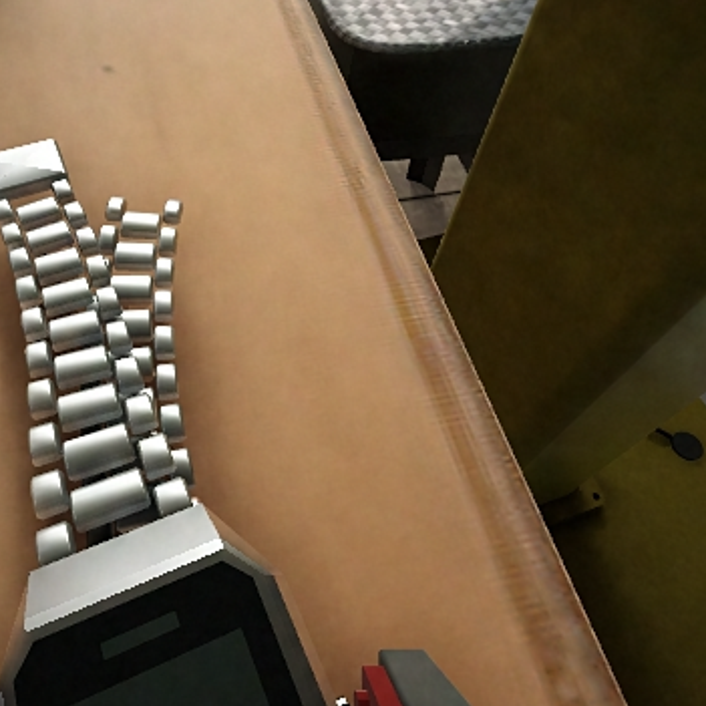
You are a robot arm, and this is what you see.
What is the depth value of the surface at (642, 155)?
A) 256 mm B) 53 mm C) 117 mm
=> A
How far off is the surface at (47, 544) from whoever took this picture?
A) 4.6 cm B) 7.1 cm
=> B
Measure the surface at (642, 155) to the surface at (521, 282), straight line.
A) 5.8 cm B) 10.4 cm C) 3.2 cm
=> B
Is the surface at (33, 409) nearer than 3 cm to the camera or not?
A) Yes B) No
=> B
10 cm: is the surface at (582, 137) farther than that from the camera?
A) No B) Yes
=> B
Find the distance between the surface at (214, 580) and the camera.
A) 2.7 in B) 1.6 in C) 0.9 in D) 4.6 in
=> A
